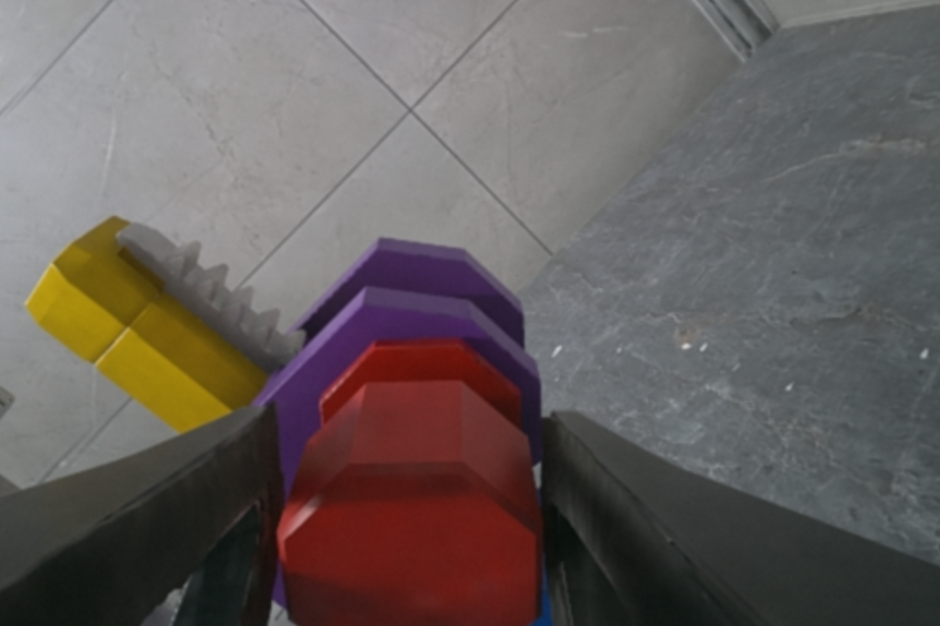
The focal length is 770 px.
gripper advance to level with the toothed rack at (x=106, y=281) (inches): 1.0
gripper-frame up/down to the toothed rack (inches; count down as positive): -0.6
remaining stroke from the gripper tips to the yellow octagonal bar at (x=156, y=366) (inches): 1.0
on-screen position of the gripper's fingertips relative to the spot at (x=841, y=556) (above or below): above
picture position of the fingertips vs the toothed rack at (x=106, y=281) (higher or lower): lower
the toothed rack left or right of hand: left
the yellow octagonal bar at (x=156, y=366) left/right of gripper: left
